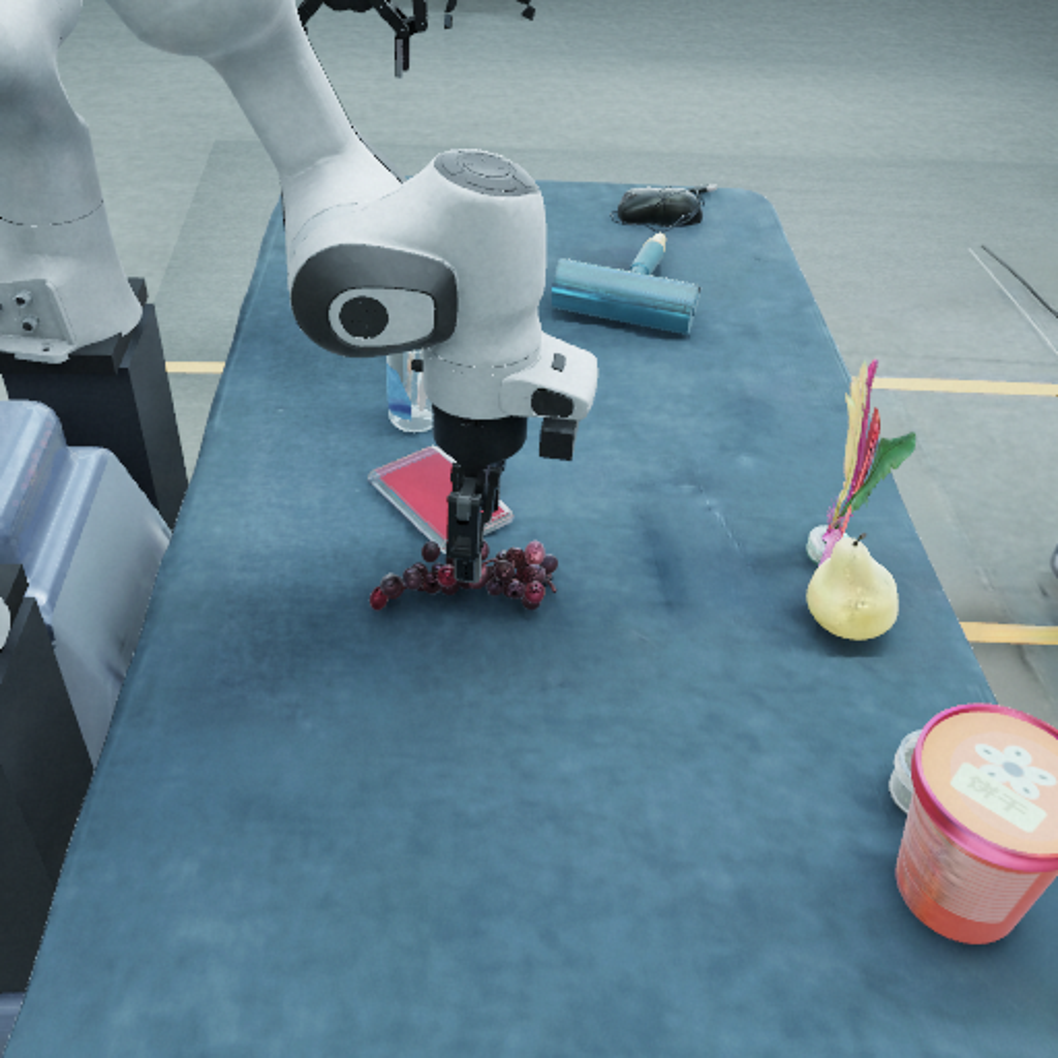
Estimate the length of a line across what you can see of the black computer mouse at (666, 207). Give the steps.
Real span ~ 12.4 cm
Edges: (611, 211), (700, 206)
Span in the image = sqrt((700 - 611)**2 + (211 - 206)**2) = 89 px
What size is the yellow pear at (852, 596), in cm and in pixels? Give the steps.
Real span ~ 8.0 cm
Edges: (828, 558), (877, 636)
Span in the image = sqrt((877 - 828)**2 + (636 - 558)**2) = 92 px
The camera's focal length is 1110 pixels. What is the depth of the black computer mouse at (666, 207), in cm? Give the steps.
Depth = focal length * real span / span in the image = 1110 * 12.4 / 89 = 154.7 cm
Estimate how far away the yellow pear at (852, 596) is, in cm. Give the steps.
Depth = focal length * real span / span in the image = 1110 * 8.0 / 92 = 96.5 cm
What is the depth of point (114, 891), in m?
0.761
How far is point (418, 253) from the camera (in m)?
0.727
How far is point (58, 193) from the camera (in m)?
1.124
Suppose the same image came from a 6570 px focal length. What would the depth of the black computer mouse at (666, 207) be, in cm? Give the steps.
Depth = focal length * real span / span in the image = 6570 * 12.4 / 89 = 915.4 cm
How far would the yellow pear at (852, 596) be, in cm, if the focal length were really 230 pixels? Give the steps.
Depth = focal length * real span / span in the image = 230 * 8.0 / 92 = 20.0 cm
